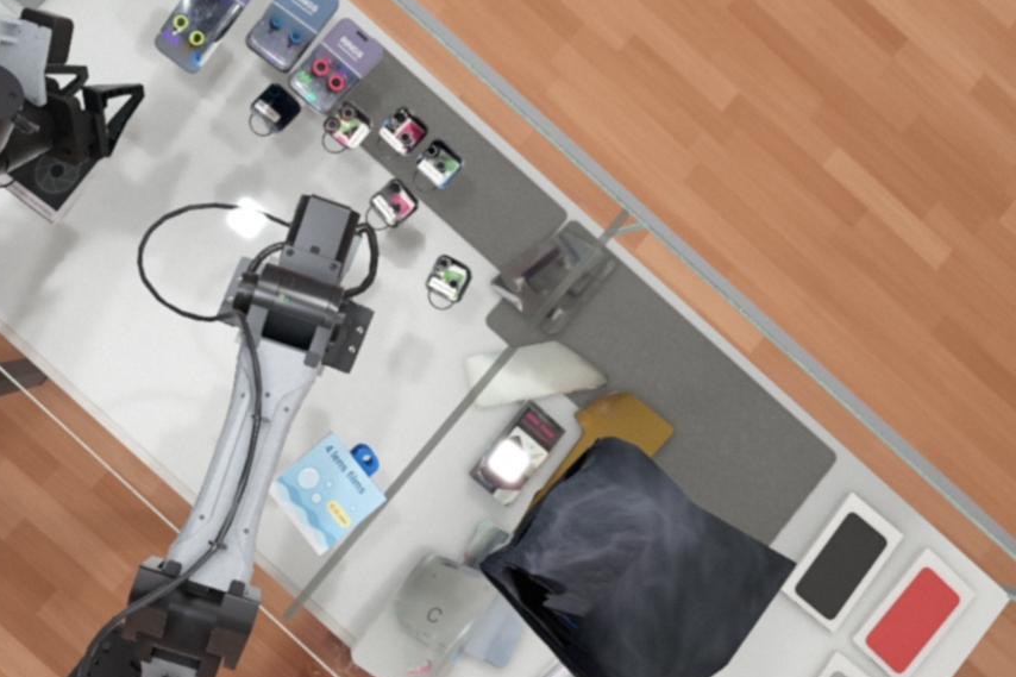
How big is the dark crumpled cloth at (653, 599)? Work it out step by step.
True size ≈ 29.6 cm
Endpoints: (531, 501), (730, 661)
Size in pixels = √((730 - 531)² + (661 - 501)²) = 255 px
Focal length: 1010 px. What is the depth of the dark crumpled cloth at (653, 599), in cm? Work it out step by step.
Depth = focal length × true size / size in pixels = 1010 × 29.6 / 255 = 117.2 cm
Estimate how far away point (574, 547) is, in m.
1.072
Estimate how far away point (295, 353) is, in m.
0.767
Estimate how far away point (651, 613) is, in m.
1.116
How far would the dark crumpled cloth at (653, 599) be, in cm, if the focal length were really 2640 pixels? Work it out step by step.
Depth = focal length × true size / size in pixels = 2640 × 29.6 / 255 = 306.4 cm
